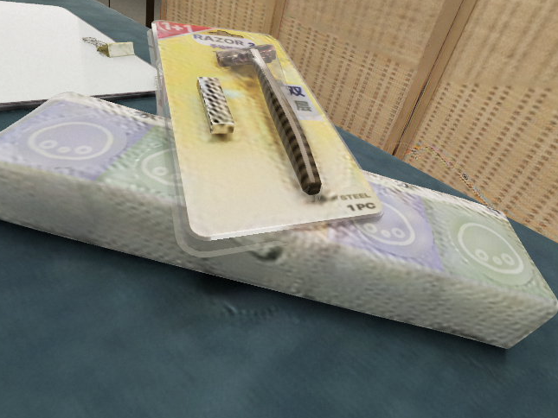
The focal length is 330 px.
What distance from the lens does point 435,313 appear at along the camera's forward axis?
164 millimetres

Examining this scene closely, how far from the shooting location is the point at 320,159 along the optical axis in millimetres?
177

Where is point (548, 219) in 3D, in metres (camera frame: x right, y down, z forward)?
(0.475, 0.017, 0.543)

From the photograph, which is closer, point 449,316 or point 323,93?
point 449,316

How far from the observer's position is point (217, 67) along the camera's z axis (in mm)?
209

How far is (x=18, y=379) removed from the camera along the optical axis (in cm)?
12.7

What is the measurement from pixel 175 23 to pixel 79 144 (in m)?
0.122

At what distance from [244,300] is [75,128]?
12.0 centimetres

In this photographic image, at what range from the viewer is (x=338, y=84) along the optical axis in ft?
2.855

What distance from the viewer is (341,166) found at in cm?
17.8

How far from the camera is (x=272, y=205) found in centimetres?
14.9

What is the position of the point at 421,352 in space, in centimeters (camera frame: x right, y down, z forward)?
(7.2, 7.0, 16.4)

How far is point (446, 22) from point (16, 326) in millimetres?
814

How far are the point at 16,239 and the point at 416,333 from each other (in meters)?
0.201

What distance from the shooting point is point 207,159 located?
0.157 m

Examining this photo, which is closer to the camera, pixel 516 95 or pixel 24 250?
pixel 24 250
